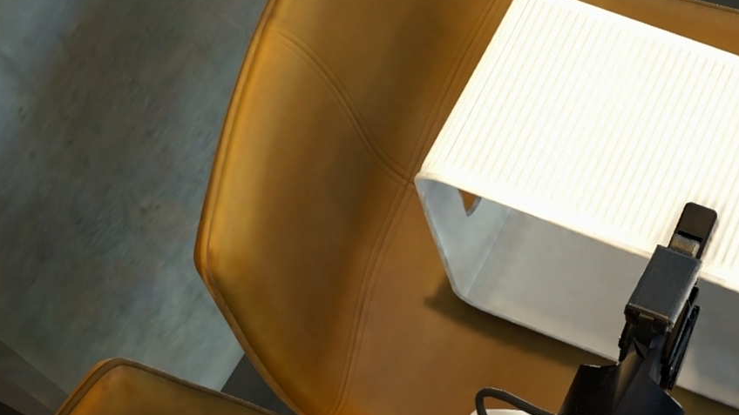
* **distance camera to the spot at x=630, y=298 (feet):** 5.0
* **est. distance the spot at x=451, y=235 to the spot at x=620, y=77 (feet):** 0.7
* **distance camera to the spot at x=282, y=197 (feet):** 5.6
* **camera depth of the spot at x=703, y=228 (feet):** 5.2
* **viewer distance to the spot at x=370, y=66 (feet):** 5.9
